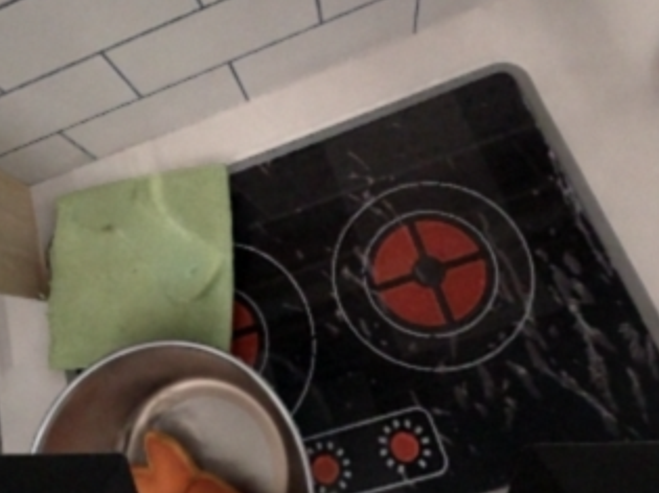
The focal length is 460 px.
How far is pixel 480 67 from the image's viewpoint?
25.8cm

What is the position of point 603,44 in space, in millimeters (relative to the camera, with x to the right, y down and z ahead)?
(133, -101, 254)

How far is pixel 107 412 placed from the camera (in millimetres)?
210

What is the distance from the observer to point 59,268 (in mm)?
240

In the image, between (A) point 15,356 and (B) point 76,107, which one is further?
(A) point 15,356

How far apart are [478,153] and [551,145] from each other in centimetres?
3.3

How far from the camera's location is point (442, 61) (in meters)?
0.261

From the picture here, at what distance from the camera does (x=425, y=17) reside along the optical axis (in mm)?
258

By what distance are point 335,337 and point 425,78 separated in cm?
14.6

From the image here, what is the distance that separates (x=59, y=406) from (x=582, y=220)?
0.803 ft

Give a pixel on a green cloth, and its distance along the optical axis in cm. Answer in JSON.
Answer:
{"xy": [166, 251], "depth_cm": 23.7}

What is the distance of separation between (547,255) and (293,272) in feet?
0.386

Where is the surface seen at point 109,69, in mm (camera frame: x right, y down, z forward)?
(-105, -83, 207)

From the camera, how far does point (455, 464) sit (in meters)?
0.209

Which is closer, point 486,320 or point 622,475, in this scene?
point 622,475

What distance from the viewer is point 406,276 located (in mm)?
230

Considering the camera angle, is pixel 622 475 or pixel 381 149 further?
pixel 381 149

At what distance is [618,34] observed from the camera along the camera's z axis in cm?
25.5
